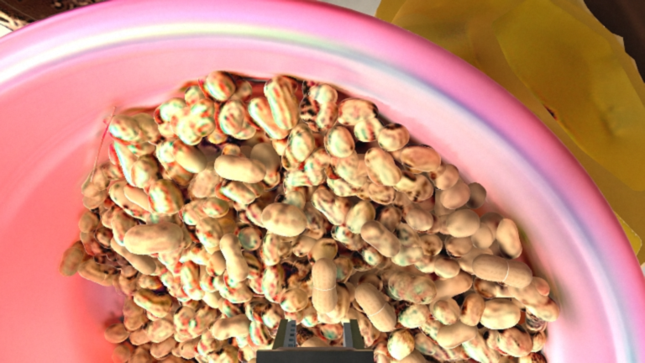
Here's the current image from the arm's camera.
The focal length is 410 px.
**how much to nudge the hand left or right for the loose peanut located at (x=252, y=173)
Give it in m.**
For the loose peanut located at (x=252, y=173): 0.034 metres to the left.

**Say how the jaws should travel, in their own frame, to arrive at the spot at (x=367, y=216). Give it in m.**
The TCP reaches the spot at (x=367, y=216) after a tool-frame translation of 0.025 metres to the right, 0.055 metres up and 0.025 metres forward.

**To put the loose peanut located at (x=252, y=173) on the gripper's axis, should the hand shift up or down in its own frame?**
For pointing at the loose peanut located at (x=252, y=173), the required vertical shift in the gripper's frame is up.

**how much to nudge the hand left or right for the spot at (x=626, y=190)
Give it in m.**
For the spot at (x=626, y=190): 0.292 metres to the right.

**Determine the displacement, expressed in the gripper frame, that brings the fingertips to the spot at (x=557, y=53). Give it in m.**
Using the gripper's own axes, the move from the fingertips to the spot at (x=557, y=53) is 0.196 metres to the right, 0.154 metres up and 0.176 metres forward.

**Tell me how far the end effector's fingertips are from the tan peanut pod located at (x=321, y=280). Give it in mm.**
It measures 34 millimetres.

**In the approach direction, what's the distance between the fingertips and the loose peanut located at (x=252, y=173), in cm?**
That'd be 2.9 centimetres.

